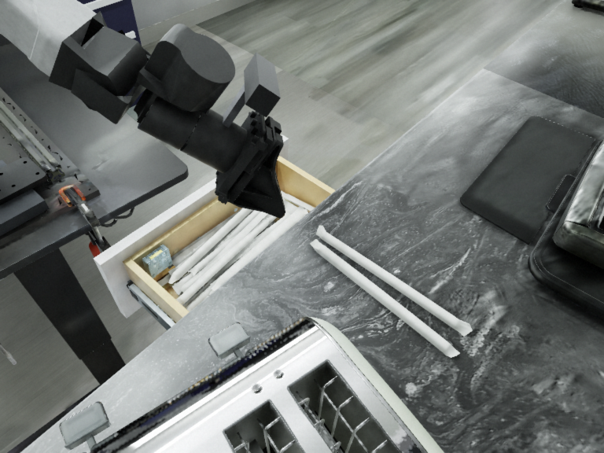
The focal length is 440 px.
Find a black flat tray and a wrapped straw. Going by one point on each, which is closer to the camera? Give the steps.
Black flat tray: at (523, 210), depth ≈ 68.7 cm
Wrapped straw: at (418, 323), depth ≈ 54.2 cm
Compare the depths: 54.2 < 68.7
Closer: wrapped straw
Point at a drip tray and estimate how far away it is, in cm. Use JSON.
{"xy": [585, 211], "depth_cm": 59.4}
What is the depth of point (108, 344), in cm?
108.5
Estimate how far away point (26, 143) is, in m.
0.791
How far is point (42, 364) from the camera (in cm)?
136.9
